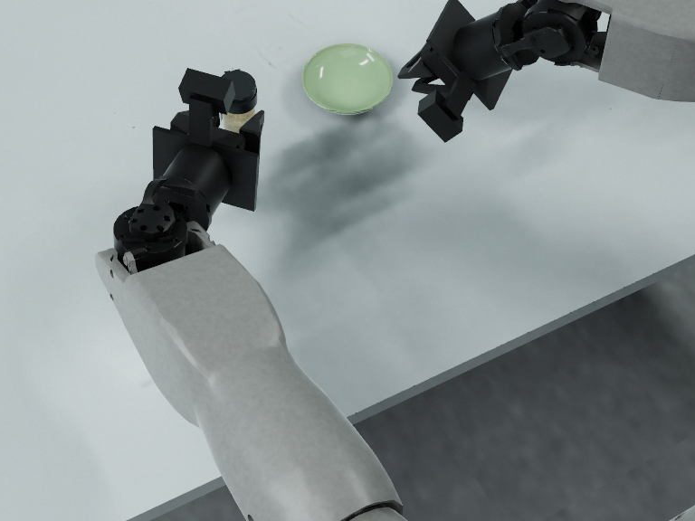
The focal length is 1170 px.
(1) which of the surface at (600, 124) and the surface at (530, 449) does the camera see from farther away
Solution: The surface at (530, 449)
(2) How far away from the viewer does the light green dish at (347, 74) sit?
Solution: 1.32 m
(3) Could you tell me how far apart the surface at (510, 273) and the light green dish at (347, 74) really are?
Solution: 0.31 m
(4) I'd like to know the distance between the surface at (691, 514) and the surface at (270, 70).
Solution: 0.84 m
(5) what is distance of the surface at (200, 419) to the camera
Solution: 0.90 m
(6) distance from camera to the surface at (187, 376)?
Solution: 0.90 m
